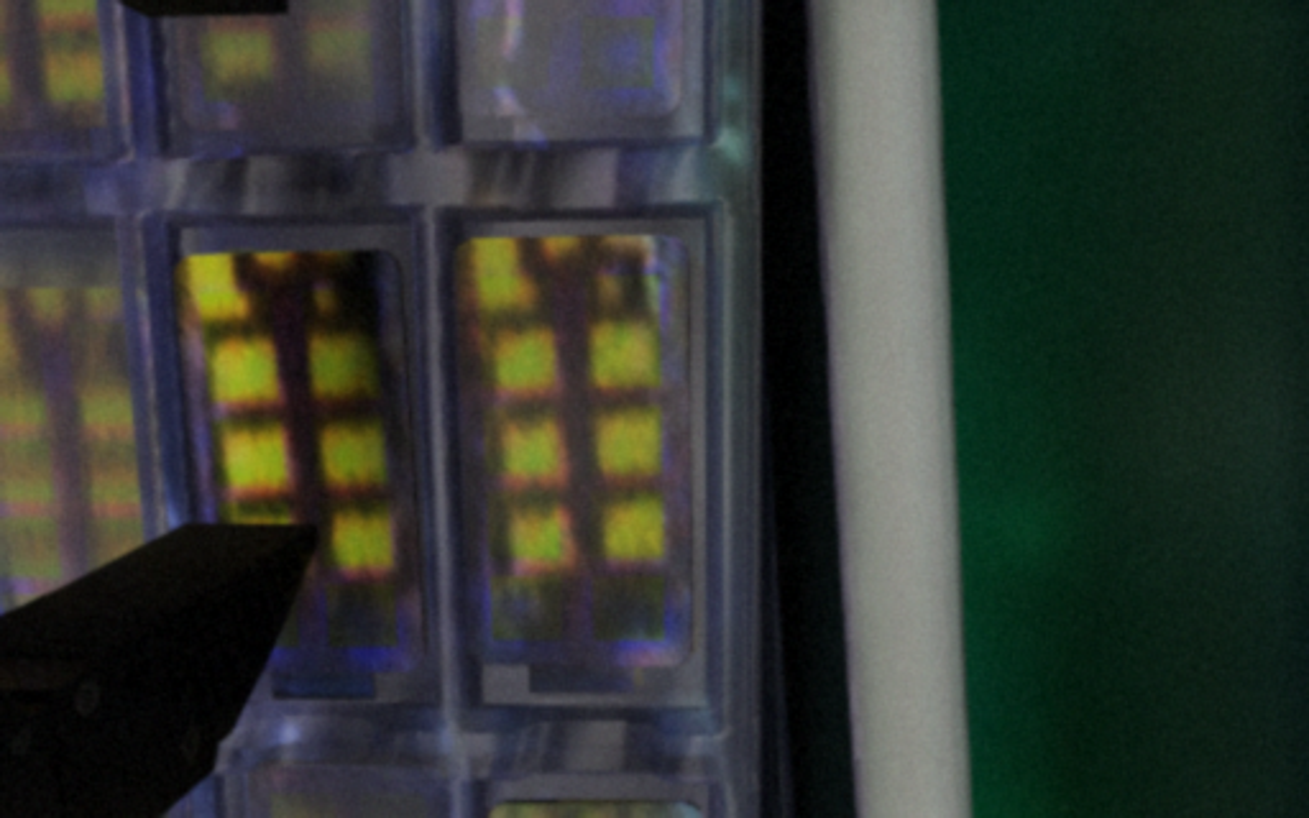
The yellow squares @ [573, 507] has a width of 5 centimeters.
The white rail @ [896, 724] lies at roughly 32 centimeters from the camera.
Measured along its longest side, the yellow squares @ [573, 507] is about 10 centimeters.
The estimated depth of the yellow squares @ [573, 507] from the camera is 21 centimeters.
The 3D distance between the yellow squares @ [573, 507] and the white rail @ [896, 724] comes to 18 centimeters.
